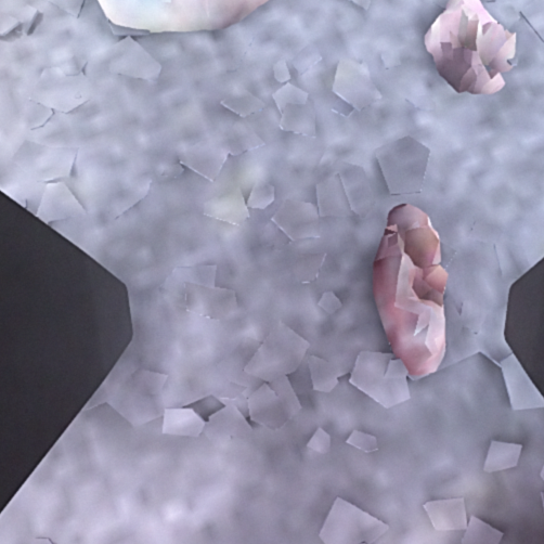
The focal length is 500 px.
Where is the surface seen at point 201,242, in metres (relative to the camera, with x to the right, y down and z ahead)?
(-0.017, -0.008, 0.124)

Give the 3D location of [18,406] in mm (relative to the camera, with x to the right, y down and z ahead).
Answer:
(-32, 17, 71)

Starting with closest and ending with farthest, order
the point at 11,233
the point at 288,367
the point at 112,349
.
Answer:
the point at 11,233 < the point at 112,349 < the point at 288,367

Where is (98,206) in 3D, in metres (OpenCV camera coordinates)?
(-0.042, -0.017, 0.127)

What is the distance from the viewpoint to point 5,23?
0.129 meters

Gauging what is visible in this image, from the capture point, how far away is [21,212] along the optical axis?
0.068 meters

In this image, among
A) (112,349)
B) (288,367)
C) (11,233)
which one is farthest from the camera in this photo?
(288,367)

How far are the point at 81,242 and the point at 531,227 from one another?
0.367 feet

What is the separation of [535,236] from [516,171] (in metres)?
0.018

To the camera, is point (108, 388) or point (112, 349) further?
point (108, 388)

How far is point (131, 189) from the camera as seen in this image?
125mm

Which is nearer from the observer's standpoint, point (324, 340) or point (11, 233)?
point (11, 233)

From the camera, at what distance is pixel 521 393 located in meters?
0.117

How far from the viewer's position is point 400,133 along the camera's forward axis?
0.124 m

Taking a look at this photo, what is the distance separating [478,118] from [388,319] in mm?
59

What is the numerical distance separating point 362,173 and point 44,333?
0.079 meters

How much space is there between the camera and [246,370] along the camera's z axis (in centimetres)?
11.9

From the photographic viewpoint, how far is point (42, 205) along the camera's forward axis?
0.125 metres

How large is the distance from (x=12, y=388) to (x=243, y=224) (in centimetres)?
6.6

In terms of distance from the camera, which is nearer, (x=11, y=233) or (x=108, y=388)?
(x=11, y=233)

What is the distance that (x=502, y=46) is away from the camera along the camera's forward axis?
0.398ft

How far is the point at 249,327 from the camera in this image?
123 millimetres

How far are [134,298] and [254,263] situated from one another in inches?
1.14
